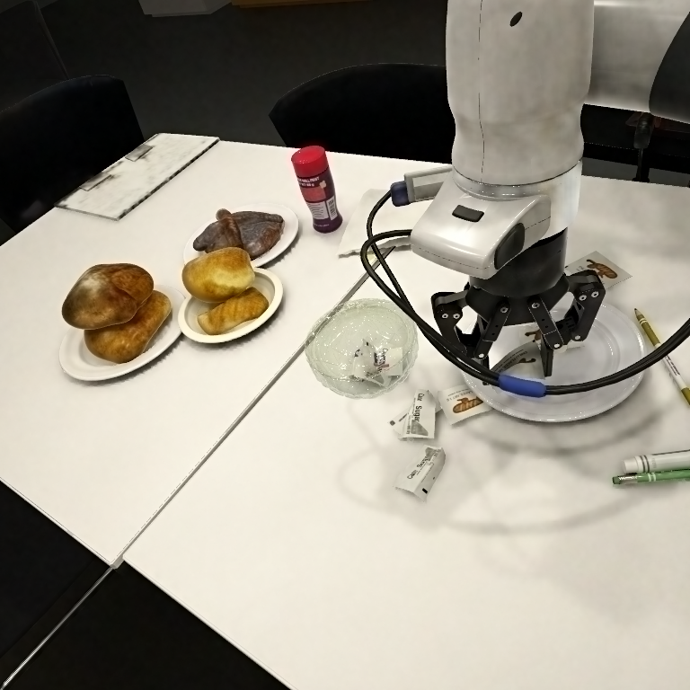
please estimate depth for the surface at x=556, y=185
Tell me briefly.
Answer:
392 mm.
Can you tell how far the clear round dishware located at x=347, y=353 is from the camera? Tell me briefly.
Answer:
Somewhere near 617 mm.
Does the golden bread roll located at x=234, y=272 appear deeper in the image than the surface at x=619, y=497?
Answer:
yes
What depth does the camera see the brown bread roll located at x=115, y=284 at? Answer in a sentence.
Answer:
That's 789 mm.
